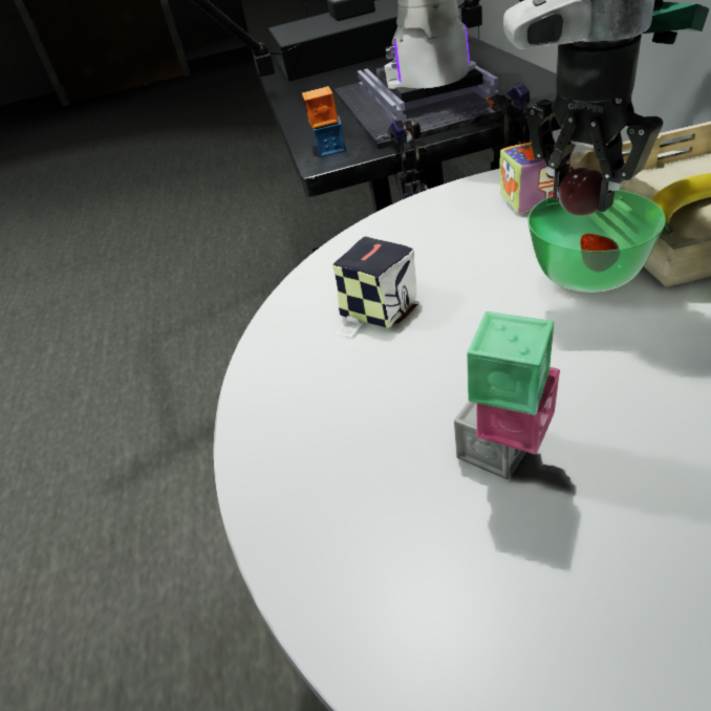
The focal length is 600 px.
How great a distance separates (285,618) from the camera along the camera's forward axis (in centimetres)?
47.9

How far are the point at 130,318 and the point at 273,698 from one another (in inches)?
60.61

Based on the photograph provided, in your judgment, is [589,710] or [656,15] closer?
[589,710]

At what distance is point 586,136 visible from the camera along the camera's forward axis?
626 mm

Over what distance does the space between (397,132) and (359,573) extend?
821mm

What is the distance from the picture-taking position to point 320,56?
1686 mm

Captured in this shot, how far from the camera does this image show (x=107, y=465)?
1.69 m

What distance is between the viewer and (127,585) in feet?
4.52

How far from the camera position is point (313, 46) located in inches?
65.71

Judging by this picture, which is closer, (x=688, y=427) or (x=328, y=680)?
(x=328, y=680)

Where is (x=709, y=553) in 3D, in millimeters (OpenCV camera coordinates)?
(278, 155, 464)

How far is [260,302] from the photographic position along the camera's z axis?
219.0 centimetres

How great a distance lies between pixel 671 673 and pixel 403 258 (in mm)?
487

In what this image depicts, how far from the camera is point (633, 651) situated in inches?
16.46

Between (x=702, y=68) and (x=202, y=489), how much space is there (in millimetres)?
1875

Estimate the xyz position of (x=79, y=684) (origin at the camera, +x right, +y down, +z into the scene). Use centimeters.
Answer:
(-56.9, 67.7, 121.9)

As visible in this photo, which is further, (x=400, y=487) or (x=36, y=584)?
(x=36, y=584)

